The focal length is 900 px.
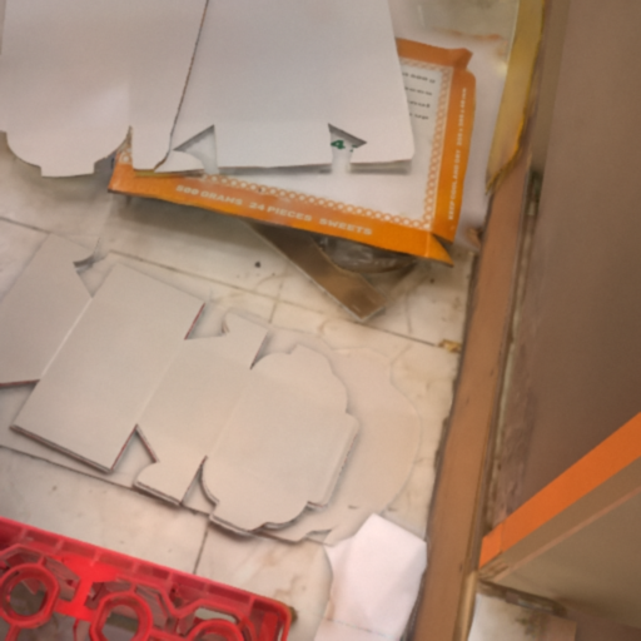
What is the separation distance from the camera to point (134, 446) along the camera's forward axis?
88.7 cm

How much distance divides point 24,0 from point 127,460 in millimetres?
608

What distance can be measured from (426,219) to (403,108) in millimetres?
146

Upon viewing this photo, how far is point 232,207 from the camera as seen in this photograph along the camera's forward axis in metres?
0.98

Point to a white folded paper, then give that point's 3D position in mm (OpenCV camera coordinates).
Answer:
(389, 580), at (65, 245, 845)

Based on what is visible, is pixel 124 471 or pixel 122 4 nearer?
pixel 124 471

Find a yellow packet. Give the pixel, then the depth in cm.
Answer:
(513, 83), 112.9 cm

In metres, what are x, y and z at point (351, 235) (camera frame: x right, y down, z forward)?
(0.034, -0.094, 0.996)

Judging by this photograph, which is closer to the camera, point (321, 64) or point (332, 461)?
point (332, 461)

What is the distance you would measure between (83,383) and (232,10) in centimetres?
51.7

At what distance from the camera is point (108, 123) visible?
1.01m

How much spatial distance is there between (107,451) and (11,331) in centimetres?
16.4

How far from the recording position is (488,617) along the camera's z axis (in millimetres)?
688

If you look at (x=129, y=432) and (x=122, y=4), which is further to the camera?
(x=122, y=4)

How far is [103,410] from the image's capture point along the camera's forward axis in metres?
0.89

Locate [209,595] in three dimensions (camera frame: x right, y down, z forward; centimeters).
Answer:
(-7.9, 19.6, 63.9)

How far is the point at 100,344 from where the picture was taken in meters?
0.92

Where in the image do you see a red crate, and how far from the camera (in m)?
(73, 569), 0.632 m

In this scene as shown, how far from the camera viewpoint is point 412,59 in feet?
3.70

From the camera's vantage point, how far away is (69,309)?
93.6 centimetres
